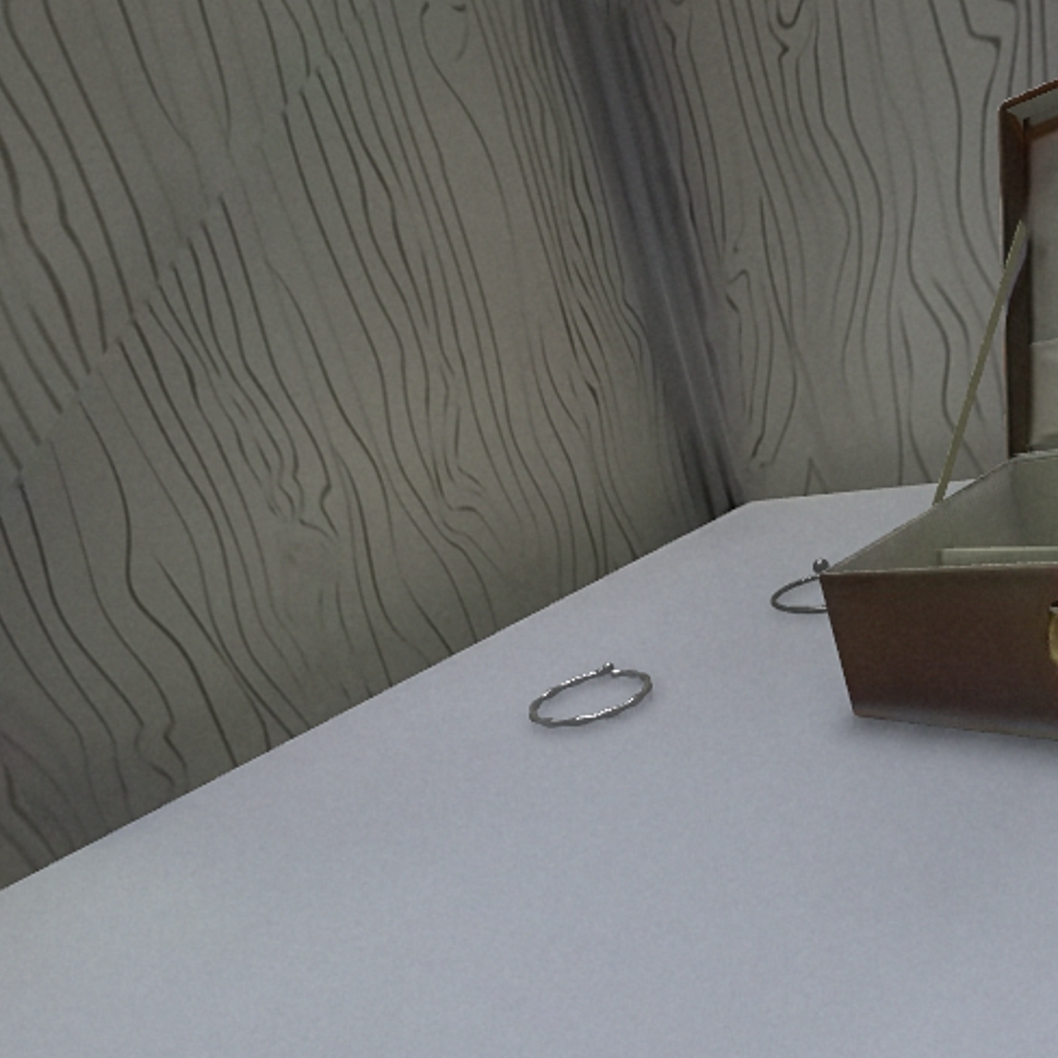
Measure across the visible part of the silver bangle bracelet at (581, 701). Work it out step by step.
Real span ≈ 6.3 cm
Edges: (535, 722), (645, 673)
Span in the image = sqrt((645 - 535)^2 + (722 - 673)^2) = 120 px
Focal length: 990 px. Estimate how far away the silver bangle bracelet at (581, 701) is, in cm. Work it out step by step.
Distance from the camera = focal length * real span / span in the image = 990 * 6.3 / 120 = 52.0 cm
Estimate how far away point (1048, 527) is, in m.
0.494
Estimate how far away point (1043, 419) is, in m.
0.502
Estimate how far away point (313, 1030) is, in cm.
30.3
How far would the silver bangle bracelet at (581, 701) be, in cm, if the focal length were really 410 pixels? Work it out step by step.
Distance from the camera = focal length * real span / span in the image = 410 * 6.3 / 120 = 21.5 cm
